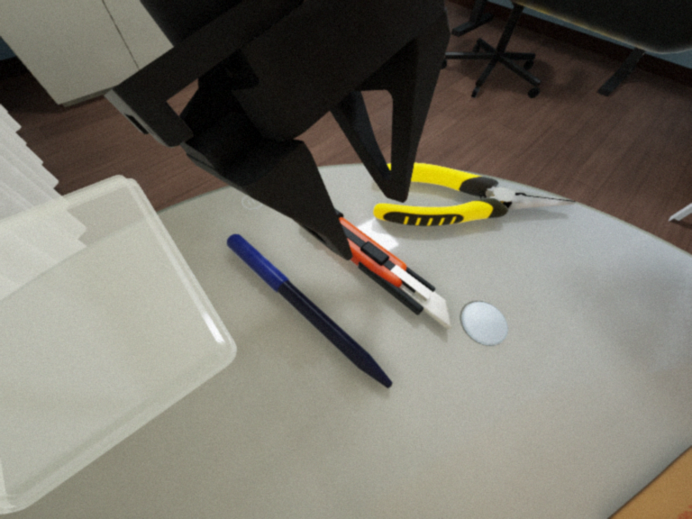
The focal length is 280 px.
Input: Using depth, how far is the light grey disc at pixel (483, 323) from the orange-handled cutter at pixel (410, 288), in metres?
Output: 0.049 m
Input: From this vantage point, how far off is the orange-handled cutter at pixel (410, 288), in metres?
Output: 0.174 m
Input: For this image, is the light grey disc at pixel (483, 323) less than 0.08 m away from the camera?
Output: nope
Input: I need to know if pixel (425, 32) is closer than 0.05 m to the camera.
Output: nope
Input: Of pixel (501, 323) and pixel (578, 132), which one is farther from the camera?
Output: pixel (578, 132)
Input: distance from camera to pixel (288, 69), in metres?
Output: 0.067 m
